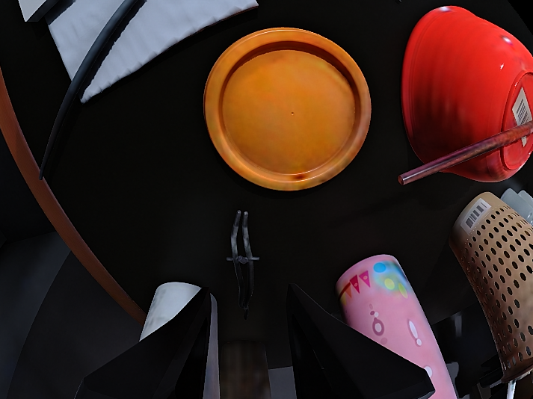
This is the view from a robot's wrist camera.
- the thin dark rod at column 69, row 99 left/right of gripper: left
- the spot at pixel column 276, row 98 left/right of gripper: right
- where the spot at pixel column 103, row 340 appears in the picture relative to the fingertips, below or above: below
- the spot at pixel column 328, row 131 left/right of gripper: right
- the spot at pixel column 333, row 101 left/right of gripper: right
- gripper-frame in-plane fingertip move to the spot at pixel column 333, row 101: 4cm right / 9cm up
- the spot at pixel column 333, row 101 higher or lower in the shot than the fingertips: higher
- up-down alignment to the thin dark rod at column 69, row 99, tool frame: 10cm up
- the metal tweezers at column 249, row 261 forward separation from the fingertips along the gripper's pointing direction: 5cm
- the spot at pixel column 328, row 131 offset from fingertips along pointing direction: 3cm
